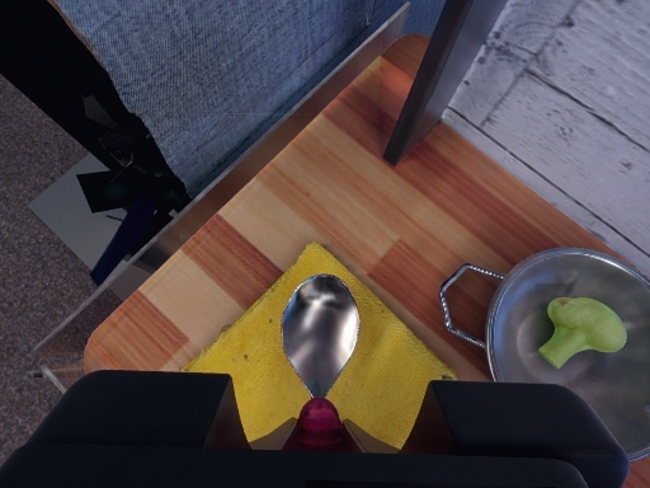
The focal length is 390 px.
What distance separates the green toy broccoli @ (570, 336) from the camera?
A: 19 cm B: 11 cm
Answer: A
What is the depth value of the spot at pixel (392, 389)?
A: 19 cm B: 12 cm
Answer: A
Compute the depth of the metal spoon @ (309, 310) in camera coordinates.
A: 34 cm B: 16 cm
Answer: B
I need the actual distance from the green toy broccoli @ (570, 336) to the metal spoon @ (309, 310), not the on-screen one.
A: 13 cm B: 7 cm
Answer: A
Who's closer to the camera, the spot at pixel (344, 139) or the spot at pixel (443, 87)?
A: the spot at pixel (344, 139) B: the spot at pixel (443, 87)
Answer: B
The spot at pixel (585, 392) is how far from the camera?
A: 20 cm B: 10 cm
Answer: A
